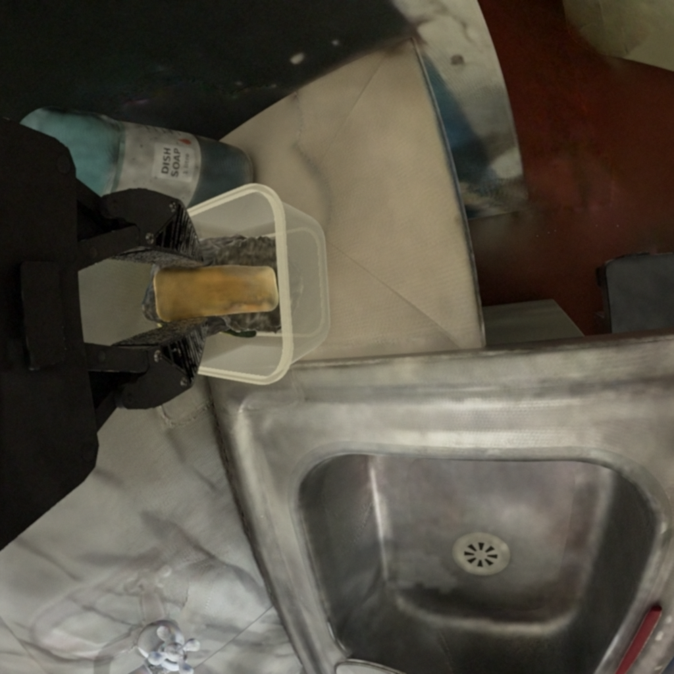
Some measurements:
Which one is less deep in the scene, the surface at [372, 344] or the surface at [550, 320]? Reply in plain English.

The surface at [372, 344].

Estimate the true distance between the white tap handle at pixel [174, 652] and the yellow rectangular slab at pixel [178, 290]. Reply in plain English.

Around 11.8 inches, point to point.

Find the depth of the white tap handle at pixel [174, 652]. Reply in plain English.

7.2 inches from the camera.

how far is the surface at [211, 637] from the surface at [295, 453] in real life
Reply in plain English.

That's roughly 10.9 inches.

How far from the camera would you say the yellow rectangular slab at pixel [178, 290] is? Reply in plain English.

Maybe 6.8 inches.

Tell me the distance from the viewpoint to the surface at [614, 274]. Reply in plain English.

That's 20.5 inches.

